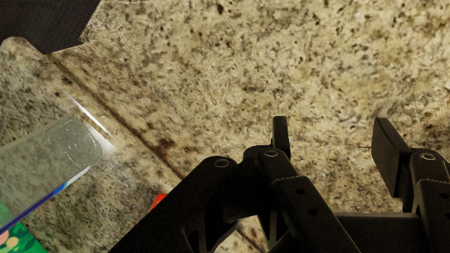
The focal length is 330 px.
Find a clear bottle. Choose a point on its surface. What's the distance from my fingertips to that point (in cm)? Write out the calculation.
Where the fingertips would meet: pixel (328, 132), depth ≈ 17.0 cm
Clear bottle: pixel (32, 165), depth ≈ 28.7 cm
Forward = object depth − fingertip depth = 28.7 − 17.0 = 11.7 cm
Right of the fingertips ≈ -23.8 cm
Down from the fingertips ≈ 4.3 cm
Straight-line distance = √(forward² + right² + down²) = √(11.7² + (-23.8)² + 4.3²) = 26.9 cm
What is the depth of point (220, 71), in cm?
42.1
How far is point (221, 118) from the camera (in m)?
0.445
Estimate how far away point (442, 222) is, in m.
0.083
